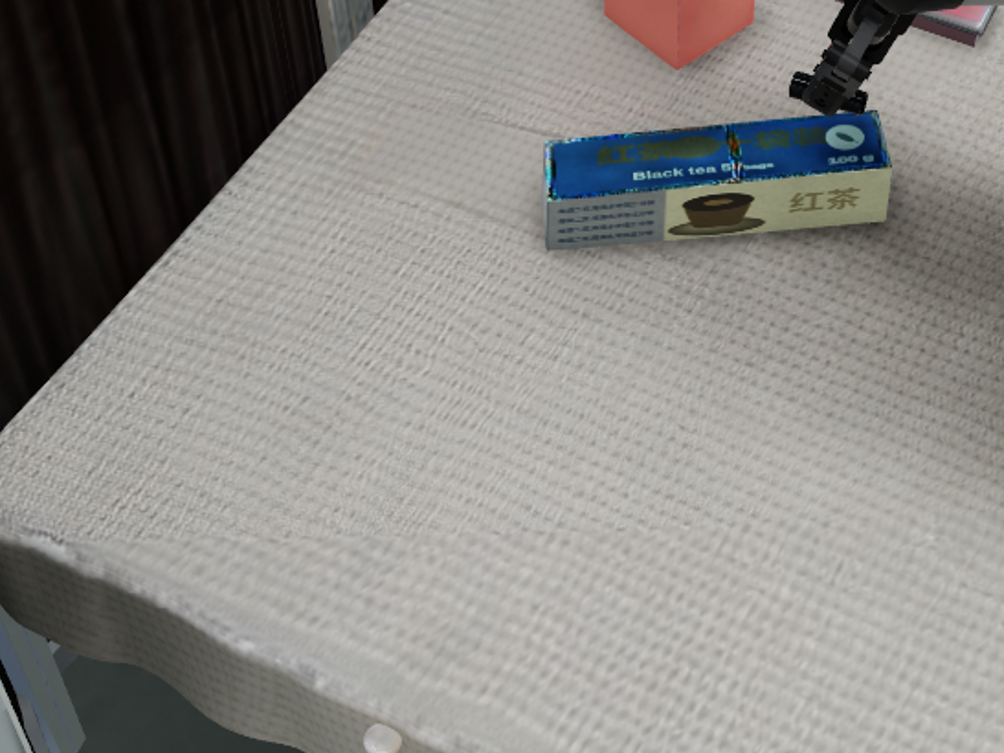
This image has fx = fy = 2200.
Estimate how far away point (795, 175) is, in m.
1.31
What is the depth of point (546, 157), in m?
1.32
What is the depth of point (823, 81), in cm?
122.3
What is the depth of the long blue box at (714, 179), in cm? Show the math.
Actual size ≈ 21.0 cm
Edges: (541, 195), (891, 164)
Size in pixels = √((891 − 541)² + (195 − 164)²) = 351 px
Distance from the camera = focal length × actual size / size in pixels = 2200 × 21.0 / 351 = 131.6 cm
